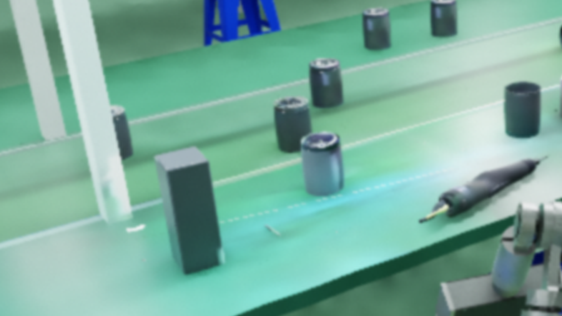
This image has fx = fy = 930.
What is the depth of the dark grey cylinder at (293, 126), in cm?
182.7
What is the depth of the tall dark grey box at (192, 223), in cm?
136.1
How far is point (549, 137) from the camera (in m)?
1.771
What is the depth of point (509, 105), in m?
1.748
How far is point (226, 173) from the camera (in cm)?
170.6
